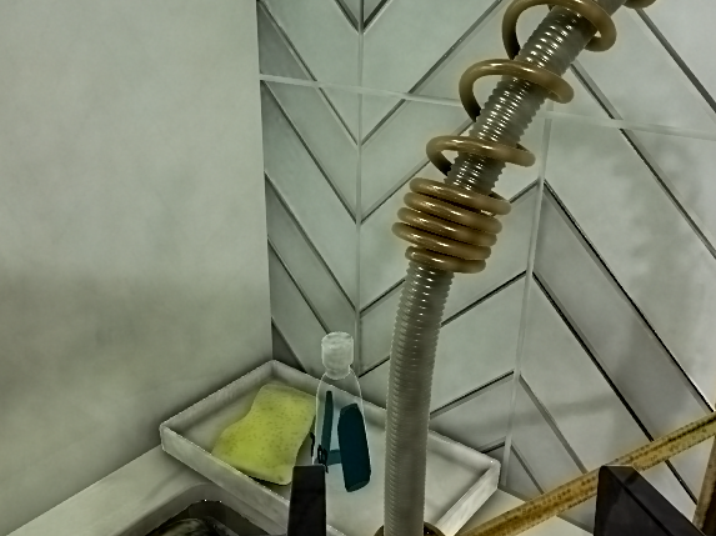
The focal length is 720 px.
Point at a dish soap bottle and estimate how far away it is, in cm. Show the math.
Pixel: (341, 435)
Edges: (316, 415), (363, 409)
Size in the image = sqrt((363 - 316)^2 + (415 - 409)^2) = 47 px
Real size: about 3.7 cm
Depth = focal length * real size / size in the image = 720 * 3.7 / 47 = 56.7 cm
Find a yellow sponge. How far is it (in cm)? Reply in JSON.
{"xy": [240, 446], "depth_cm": 59.1}
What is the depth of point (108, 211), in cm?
53.4
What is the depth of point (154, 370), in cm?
61.2
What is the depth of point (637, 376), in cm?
47.3
